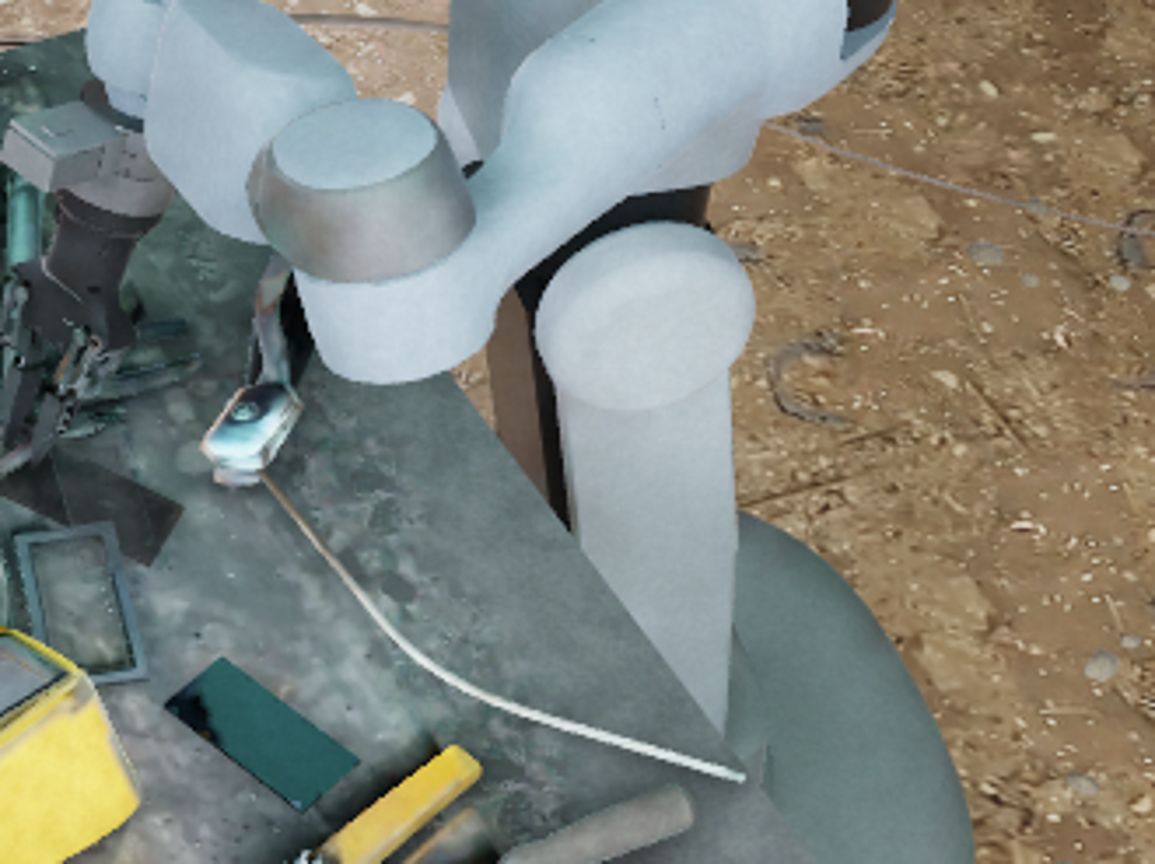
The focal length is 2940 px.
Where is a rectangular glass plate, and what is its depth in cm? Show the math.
Pixel: (278, 746)
Opposite edges: (192, 680), (332, 787)
Size in the image = √((332 - 192)² + (787 - 680)²) = 176 px
Actual size ≈ 10.8 cm
Depth = focal length × actual size / size in the image = 2940 × 10.8 / 176 = 180.4 cm
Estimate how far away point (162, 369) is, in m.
1.911
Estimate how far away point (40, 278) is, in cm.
181.1
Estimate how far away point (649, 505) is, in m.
2.068
